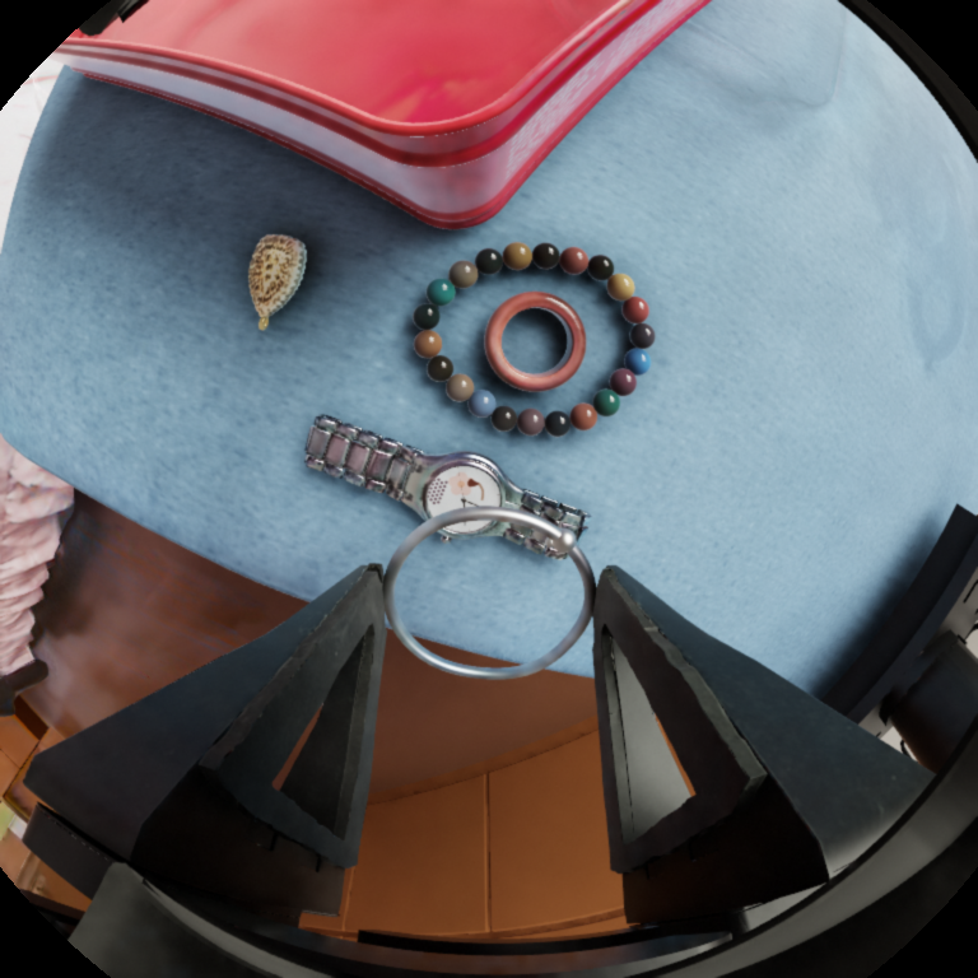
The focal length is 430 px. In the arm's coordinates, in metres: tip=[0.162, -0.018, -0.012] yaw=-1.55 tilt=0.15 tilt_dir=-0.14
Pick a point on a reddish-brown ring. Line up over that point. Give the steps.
Reddish-brown ring: at (558, 307)
Going straight down, the gripper lands at: (488, 507)
Error right in the image ≈ 0.019 m
Error up in the image ≈ 0.063 m
Image right, in the arm's axes = (cos(yaw), sin(yaw)) = (cos(-1.55), sin(-1.55)) = (0.021, -1.000)
Image up, in the arm's axes = (-sin(yaw), cos(yaw)) = (1.000, 0.021)
Move = error right × image right + error up × image up = 0.019 × (0.021, -1.000) + 0.063 × (1.000, 0.021) = (0.063, -0.018) m
New position = tip + move = (0.162, -0.018) + (0.063, -0.018) = (0.225, -0.036) m
Distance to move = √(0.063² + (-0.018)²) = 0.066 m
Lined up before the move (within 0.02 m)? 0.066 ≥ 0.02, so no
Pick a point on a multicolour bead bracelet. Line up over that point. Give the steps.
Multicolour bead bracelet: at (559, 423)
Going straight down, the gripper lands at: (488, 507)
Error right in the image ≈ 0.021 m
Error up in the image ≈ 0.029 m
Image right, in the arm's axes = (cos(yaw), sin(yaw)) = (cos(-1.55), sin(-1.55)) = (0.021, -1.000)
Image up, in the arm's axes = (-sin(yaw), cos(yaw)) = (1.000, 0.021)
Move = error right × image right + error up × image up = 0.021 × (0.021, -1.000) + 0.029 × (1.000, 0.021) = (0.029, -0.020) m
New position = tip + move = (0.162, -0.018) + (0.029, -0.020) = (0.191, -0.038) m
Distance to move = √(0.029² + (-0.020)²) = 0.035 m
Lined up before the move (within 0.02 m)? 0.035 ≥ 0.02, so no
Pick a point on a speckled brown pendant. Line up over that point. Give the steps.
Speckled brown pendant: at (273, 279)
Going straight down, the gripper lands at: (488, 507)
Error right in the image ≈ -0.063 m
Error up in the image ≈ 0.075 m
Image right, in the arm's axes = (cos(yaw), sin(yaw)) = (cos(-1.55), sin(-1.55)) = (0.021, -1.000)
Image up, in the arm's axes = (-sin(yaw), cos(yaw)) = (1.000, 0.021)
Move = error right × image right + error up × image up = -0.063 × (0.021, -1.000) + 0.075 × (1.000, 0.021) = (0.074, 0.065) m
New position = tip + move = (0.162, -0.018) + (0.074, 0.065) = (0.236, 0.047) m
Distance to move = √(0.074² + 0.065²) = 0.098 m
Lined up before the move (within 0.02 m)? 0.098 ≥ 0.02, so no
